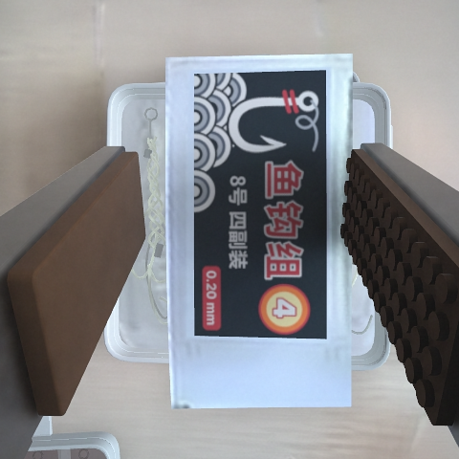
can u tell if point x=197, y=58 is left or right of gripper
Left
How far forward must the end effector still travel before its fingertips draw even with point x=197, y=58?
1.9 cm
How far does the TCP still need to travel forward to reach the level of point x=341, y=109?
1.2 cm
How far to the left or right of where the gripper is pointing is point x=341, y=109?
Right 2.2 cm
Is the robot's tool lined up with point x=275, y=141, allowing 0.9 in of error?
Yep
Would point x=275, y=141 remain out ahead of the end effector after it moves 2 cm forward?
Nope
